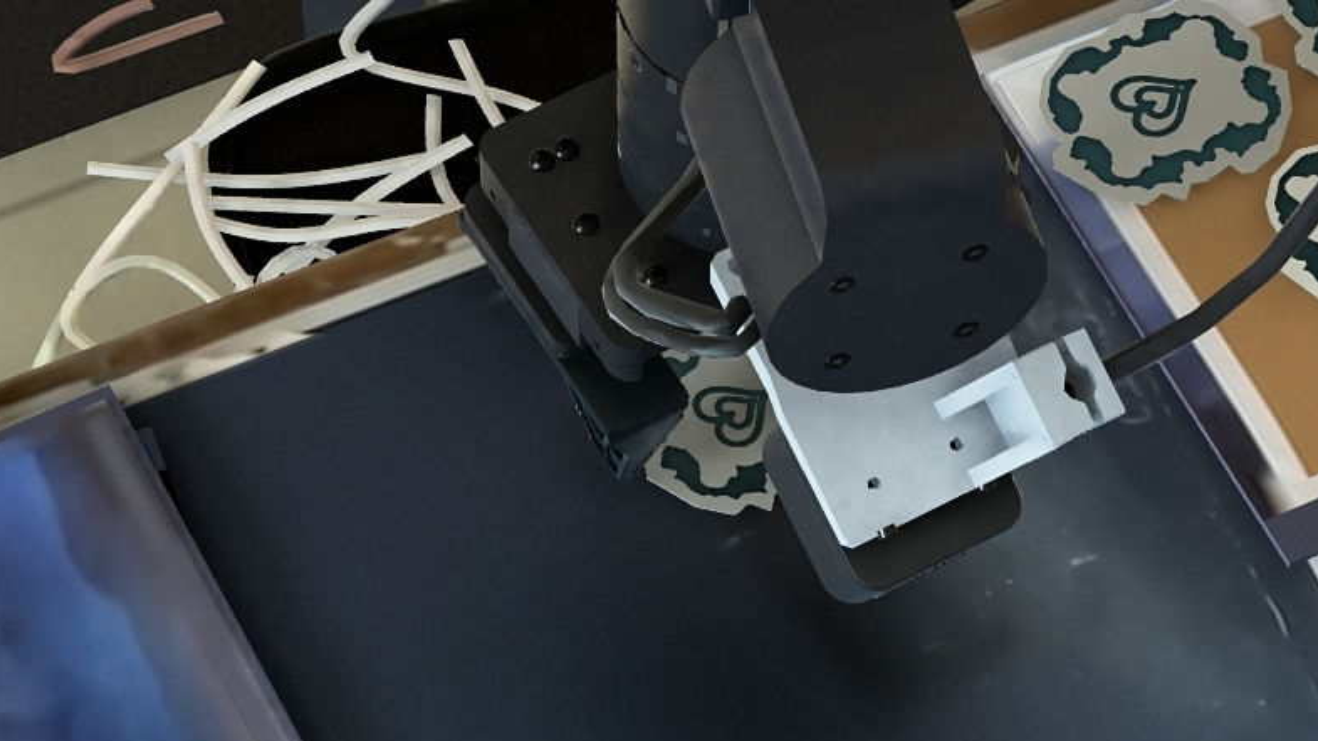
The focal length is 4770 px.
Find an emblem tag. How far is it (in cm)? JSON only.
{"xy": [1202, 118], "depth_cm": 116.1}
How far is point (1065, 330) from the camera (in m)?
1.137
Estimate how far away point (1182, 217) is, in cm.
115.0
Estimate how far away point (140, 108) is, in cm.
196.8
